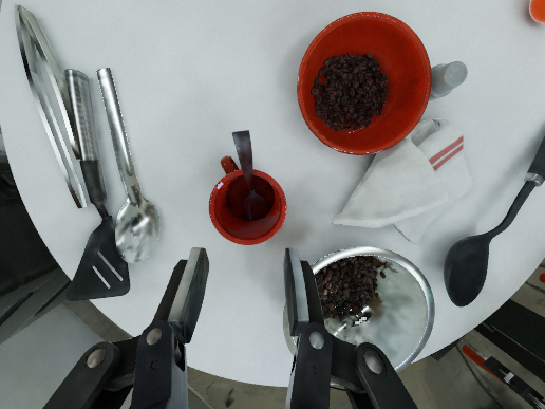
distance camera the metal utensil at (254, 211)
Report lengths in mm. Roughly 309 millimeters from the viewpoint.
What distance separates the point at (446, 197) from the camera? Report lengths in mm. The depth is 263 millimeters.
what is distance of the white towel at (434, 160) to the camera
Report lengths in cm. 28.3 centimeters from the camera.
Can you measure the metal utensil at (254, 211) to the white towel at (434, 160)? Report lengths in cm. Roughly 25.9 centimeters.
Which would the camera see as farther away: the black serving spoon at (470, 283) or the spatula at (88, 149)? That's the black serving spoon.
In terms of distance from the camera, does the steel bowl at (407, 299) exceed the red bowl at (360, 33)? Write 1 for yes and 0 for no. 1
